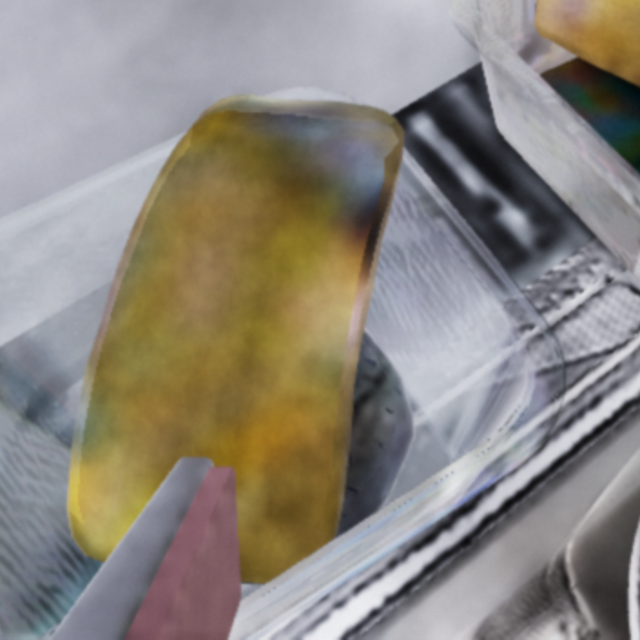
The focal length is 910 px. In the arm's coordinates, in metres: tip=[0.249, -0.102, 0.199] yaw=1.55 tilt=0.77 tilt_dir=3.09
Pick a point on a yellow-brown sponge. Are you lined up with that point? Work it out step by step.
Yellow-brown sponge: pixel (630, 24)
Going straight down, the gripper lands: below the image
Gap right in the image ≈ 0.048 m
Gap up in the image ≈ 0.148 m
Image right, in the arm's axes = (cos(yaw), sin(yaw)) = (cos(1.55), sin(1.55)) = (0.021, 1.000)
Image up, in the arm's axes = (-sin(yaw), cos(yaw)) = (-1.000, 0.021)
Move = gap right × image right + gap up × image up = 0.048 × (0.021, 1.000) + 0.148 × (-1.000, 0.021) = (-0.147, 0.051) m
Target = tip + move = (0.249, -0.102) + (-0.147, 0.051) = (0.102, -0.051) m
Distance to move = √((-0.147)² + 0.051²) = 0.156 m
Lined up (within 0.02 m)? 0.156 ≥ 0.02, so no
